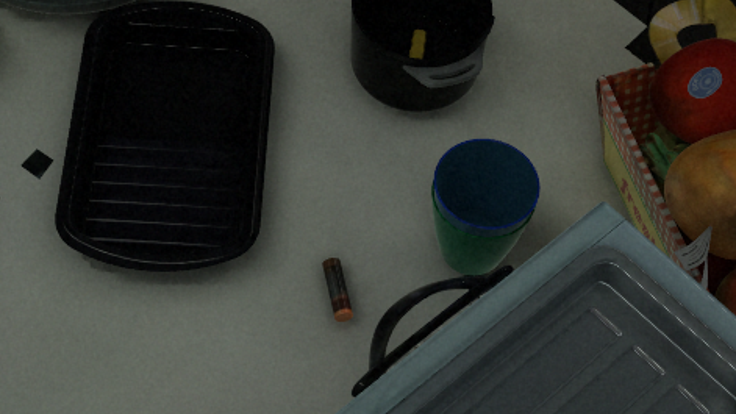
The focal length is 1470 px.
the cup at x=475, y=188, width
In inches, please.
3.1
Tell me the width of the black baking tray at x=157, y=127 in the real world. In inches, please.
6.1
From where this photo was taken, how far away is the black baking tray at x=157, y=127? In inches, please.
46.7
